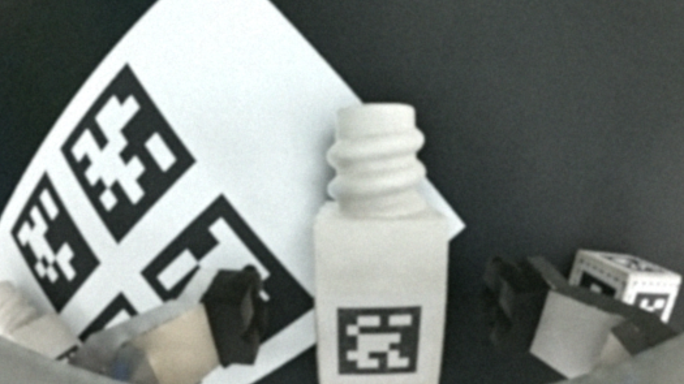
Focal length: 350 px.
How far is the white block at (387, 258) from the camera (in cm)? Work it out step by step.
True size ~ 3.0 cm
Edges: (312, 258), (446, 258)
Size in the image = 446 - 312 = 134 px
Depth = focal length * true size / size in the image = 350 * 3.0 / 134 = 7.8 cm
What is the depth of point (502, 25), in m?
0.10
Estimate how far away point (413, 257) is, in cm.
7.3
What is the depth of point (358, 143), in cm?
7.7
